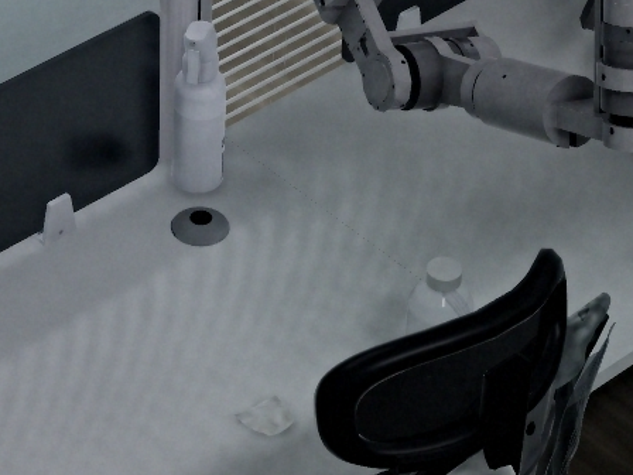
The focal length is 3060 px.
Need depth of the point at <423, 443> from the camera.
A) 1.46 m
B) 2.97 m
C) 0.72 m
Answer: B
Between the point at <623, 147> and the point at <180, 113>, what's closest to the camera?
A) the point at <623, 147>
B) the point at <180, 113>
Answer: A
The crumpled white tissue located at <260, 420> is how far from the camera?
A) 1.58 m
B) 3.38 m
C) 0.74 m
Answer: B
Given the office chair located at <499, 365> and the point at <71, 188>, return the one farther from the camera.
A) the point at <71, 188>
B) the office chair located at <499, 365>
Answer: A
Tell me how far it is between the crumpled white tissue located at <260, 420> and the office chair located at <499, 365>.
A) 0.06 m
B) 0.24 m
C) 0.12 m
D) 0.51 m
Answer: D
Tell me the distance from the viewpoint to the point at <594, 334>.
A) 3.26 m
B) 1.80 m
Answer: A
